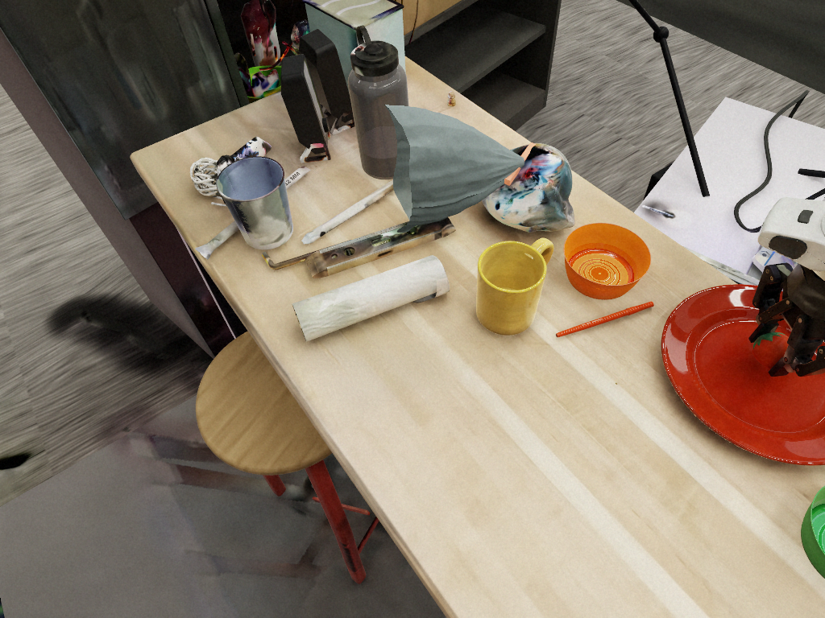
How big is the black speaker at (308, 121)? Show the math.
Real size ≈ 17.8 cm
Edge pixels: (289, 56), (319, 160)
Size in the image = √((319 − 289)² + (160 − 56)²) = 108 px
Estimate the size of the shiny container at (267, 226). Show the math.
Real size ≈ 14.1 cm
Edge pixels: (239, 159), (285, 242)
Size in the image = √((285 − 239)² + (242 − 159)²) = 95 px
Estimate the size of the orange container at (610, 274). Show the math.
Real size ≈ 11.8 cm
Edge pixels: (564, 261), (650, 261)
Size in the image = 650 − 564 = 86 px
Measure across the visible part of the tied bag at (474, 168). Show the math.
Real size ≈ 25.5 cm
Edge pixels: (394, 168), (570, 168)
Size in the image = 570 − 394 = 176 px
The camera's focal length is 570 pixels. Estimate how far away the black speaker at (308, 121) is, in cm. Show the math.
Distance from the camera = focal length × real size ÷ size in the image = 570 × 17.8 ÷ 108 = 93.9 cm
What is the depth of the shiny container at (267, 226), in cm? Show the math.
Distance from the camera = focal length × real size ÷ size in the image = 570 × 14.1 ÷ 95 = 84.6 cm
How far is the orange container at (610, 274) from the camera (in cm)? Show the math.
Distance from the camera = focal length × real size ÷ size in the image = 570 × 11.8 ÷ 86 = 78.2 cm
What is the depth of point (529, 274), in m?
0.769
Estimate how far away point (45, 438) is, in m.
1.812
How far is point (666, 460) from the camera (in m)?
0.663
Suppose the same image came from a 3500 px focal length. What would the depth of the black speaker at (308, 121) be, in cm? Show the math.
Distance from the camera = focal length × real size ÷ size in the image = 3500 × 17.8 ÷ 108 = 576.9 cm
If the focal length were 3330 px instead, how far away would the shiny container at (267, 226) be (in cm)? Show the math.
Distance from the camera = focal length × real size ÷ size in the image = 3330 × 14.1 ÷ 95 = 494.2 cm
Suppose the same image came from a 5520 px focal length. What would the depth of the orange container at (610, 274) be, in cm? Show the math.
Distance from the camera = focal length × real size ÷ size in the image = 5520 × 11.8 ÷ 86 = 757.4 cm
